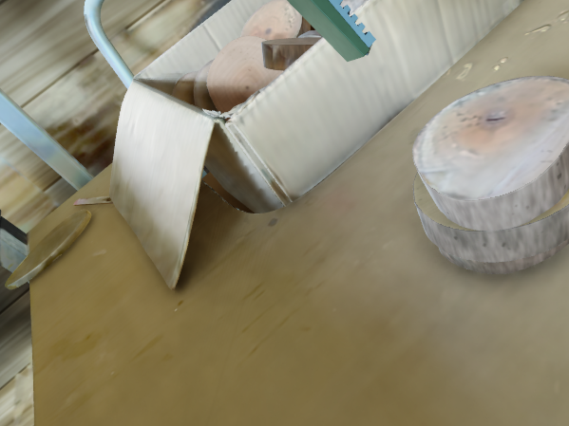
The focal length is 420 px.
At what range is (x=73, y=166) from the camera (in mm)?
571

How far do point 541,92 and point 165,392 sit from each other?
230 millimetres

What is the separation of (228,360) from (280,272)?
58 mm

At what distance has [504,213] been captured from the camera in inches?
5.45

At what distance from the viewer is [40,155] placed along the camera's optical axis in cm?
55.1

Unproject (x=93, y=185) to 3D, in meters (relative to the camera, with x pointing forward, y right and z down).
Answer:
(0.551, -0.233, -0.031)

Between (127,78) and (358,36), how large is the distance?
49.8 cm

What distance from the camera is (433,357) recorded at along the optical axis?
16.2cm

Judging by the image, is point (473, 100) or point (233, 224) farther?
point (233, 224)

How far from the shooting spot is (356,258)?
224 millimetres

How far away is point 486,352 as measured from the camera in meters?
0.152

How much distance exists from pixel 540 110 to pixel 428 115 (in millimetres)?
134

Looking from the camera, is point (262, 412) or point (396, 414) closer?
point (396, 414)

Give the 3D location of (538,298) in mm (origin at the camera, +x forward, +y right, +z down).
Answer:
(156, 101, 34)

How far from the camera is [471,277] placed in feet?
0.585

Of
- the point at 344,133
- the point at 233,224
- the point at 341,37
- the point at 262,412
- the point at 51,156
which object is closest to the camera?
the point at 341,37

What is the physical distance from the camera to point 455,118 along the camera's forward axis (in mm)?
176

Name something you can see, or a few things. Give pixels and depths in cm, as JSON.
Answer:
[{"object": "wooden disc", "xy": [502, 176], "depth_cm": 13.9}]
